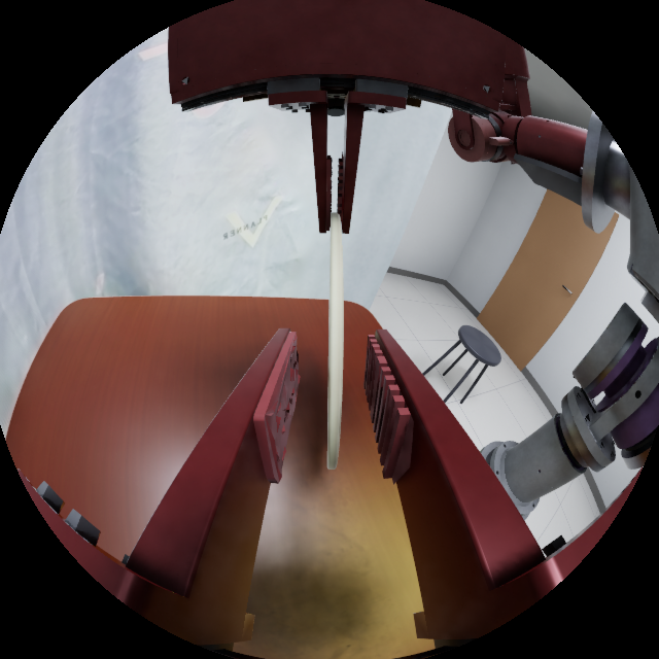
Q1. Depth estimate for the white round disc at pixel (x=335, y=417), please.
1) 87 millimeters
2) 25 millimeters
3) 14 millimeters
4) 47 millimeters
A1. 1

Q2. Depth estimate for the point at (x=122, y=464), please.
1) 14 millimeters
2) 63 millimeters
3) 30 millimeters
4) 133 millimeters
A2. 4

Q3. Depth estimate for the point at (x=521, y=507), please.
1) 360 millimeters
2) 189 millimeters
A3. 2

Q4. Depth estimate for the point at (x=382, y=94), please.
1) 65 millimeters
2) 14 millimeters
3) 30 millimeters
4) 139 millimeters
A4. 1

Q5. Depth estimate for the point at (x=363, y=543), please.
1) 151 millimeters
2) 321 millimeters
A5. 1

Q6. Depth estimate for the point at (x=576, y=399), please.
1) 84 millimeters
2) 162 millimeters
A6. 2

